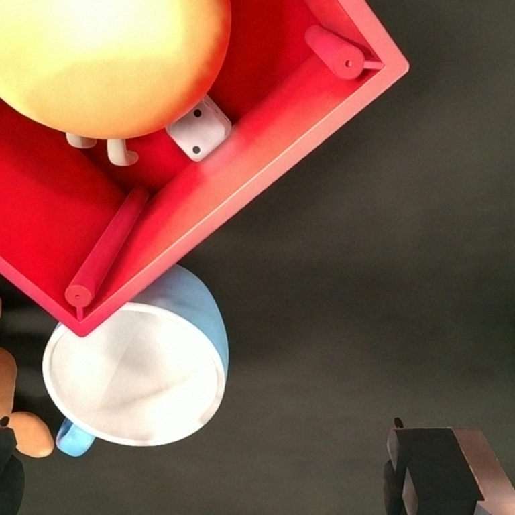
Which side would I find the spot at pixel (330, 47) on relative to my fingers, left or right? right
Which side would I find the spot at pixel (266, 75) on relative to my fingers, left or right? right
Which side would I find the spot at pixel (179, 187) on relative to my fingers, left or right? left
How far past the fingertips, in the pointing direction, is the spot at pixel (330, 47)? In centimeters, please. 5.1cm
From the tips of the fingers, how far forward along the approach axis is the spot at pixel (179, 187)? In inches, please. 3.7in
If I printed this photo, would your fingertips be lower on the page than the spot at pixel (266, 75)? yes
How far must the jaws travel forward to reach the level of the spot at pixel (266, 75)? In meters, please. 0.117m
